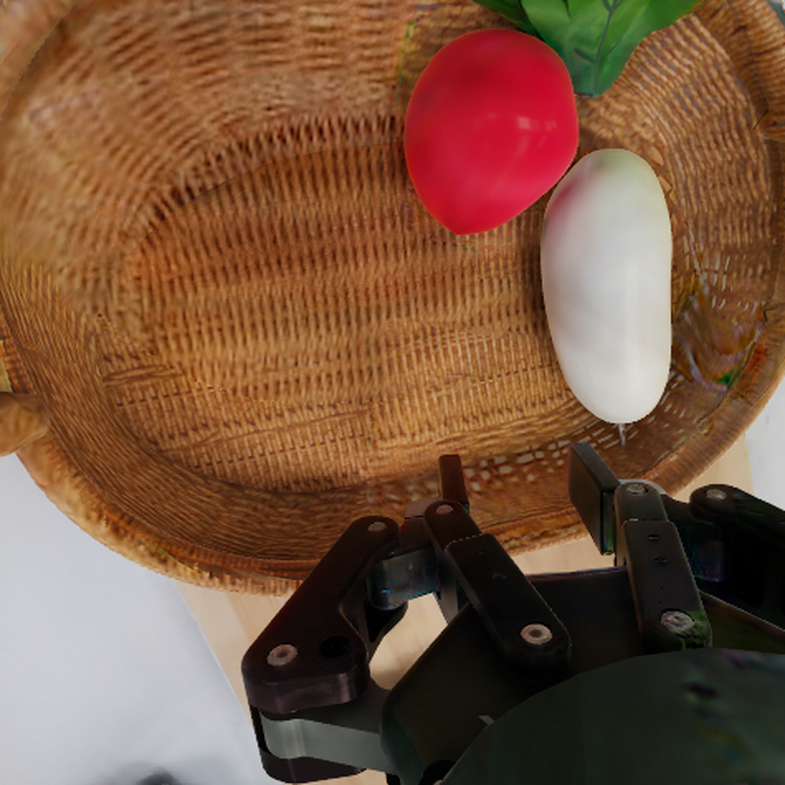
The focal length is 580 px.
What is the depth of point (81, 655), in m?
0.335
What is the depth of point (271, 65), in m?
0.246
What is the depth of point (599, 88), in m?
0.270
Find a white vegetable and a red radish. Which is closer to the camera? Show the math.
White vegetable: pixel (618, 276), depth ≈ 25.9 cm
Red radish: pixel (456, 146), depth ≈ 23.1 cm
Depths: 23.1 < 25.9
Closer to the camera: red radish
